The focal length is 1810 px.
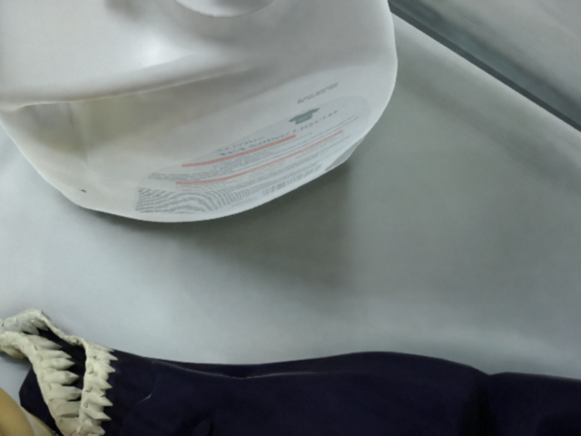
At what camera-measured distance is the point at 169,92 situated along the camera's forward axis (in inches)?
29.18

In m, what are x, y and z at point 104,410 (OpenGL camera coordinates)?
(-0.087, -0.090, -0.849)

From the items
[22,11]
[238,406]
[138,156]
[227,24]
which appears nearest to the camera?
[227,24]

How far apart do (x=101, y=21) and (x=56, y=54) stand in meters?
0.025

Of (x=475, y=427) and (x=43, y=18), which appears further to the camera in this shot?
(x=475, y=427)

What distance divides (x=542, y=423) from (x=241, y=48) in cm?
26.3

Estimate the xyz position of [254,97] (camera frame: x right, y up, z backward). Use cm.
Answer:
(-1.4, 4.9, -73.0)

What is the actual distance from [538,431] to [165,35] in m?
0.281

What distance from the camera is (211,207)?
89.5 centimetres

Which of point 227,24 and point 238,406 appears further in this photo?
point 238,406

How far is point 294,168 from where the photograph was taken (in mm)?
873

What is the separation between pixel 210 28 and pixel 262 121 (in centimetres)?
8.2

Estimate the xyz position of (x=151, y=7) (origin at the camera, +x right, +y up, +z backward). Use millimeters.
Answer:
(-54, 82, -706)

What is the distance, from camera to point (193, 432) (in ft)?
2.776

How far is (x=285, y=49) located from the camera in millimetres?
714

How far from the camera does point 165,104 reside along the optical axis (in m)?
0.747

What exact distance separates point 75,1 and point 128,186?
0.158 m

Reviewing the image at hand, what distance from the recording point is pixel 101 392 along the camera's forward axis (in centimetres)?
84.5

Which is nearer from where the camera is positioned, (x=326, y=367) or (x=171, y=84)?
(x=171, y=84)

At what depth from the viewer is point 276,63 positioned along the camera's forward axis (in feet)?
2.350

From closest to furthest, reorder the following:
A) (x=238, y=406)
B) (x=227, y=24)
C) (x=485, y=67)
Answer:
(x=227, y=24), (x=238, y=406), (x=485, y=67)

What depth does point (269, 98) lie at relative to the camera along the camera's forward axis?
2.422 feet
